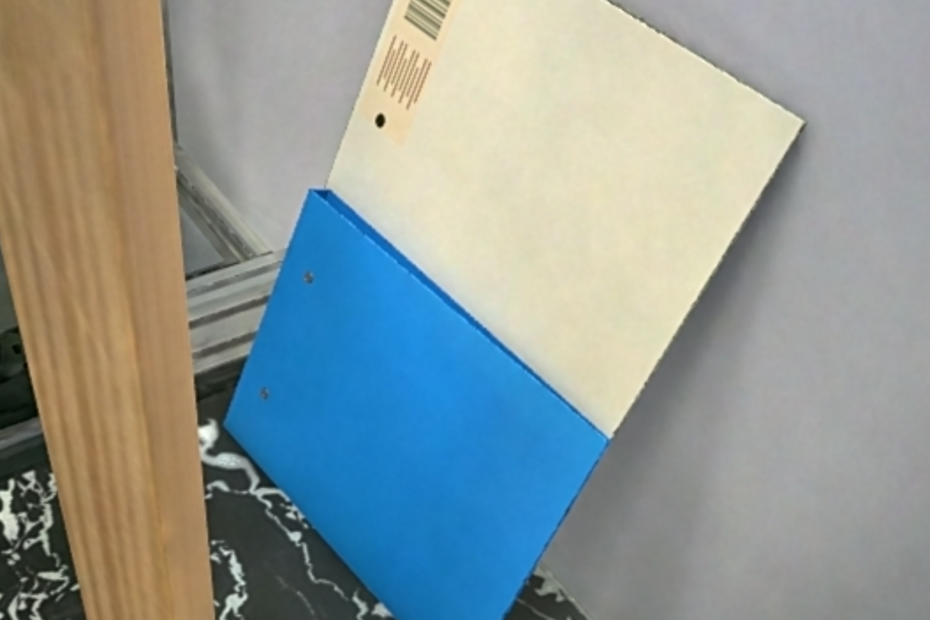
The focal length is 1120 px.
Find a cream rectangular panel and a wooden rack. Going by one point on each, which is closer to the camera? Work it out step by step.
Cream rectangular panel: at (643, 150), depth ≈ 46.4 cm
Wooden rack: at (36, 76), depth ≈ 20.7 cm
Comparison: 20.7 < 46.4
Closer to the camera: wooden rack
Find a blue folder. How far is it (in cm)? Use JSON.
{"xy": [442, 437], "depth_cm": 56.4}
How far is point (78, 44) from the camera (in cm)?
19.5
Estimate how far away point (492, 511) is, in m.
0.55
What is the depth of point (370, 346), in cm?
59.4
